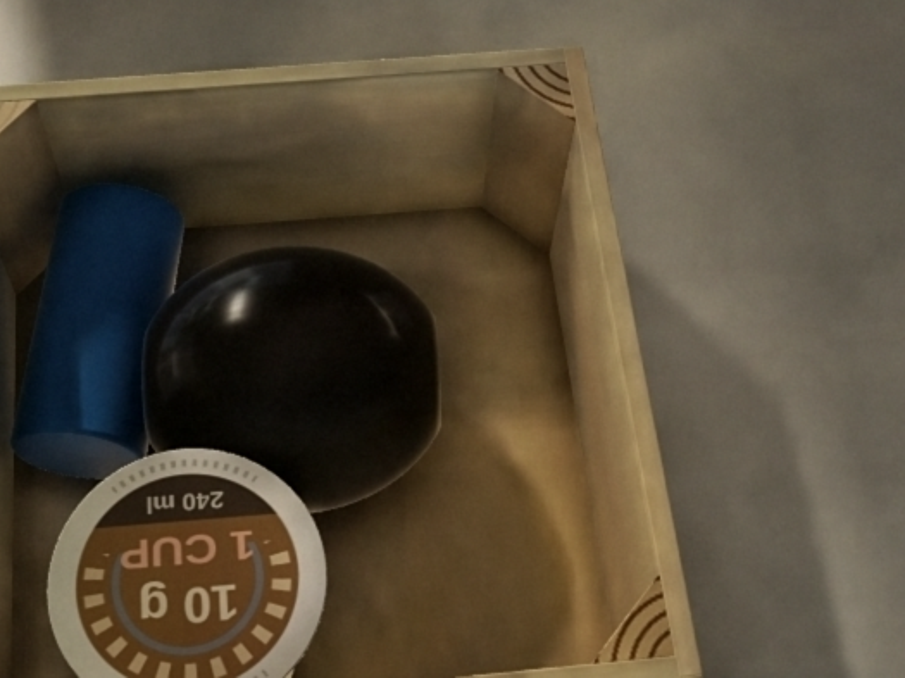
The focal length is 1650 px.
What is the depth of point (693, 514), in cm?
36.1
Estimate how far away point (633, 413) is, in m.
0.305
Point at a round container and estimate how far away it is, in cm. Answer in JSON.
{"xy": [212, 563], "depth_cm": 30.2}
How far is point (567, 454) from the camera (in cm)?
36.2
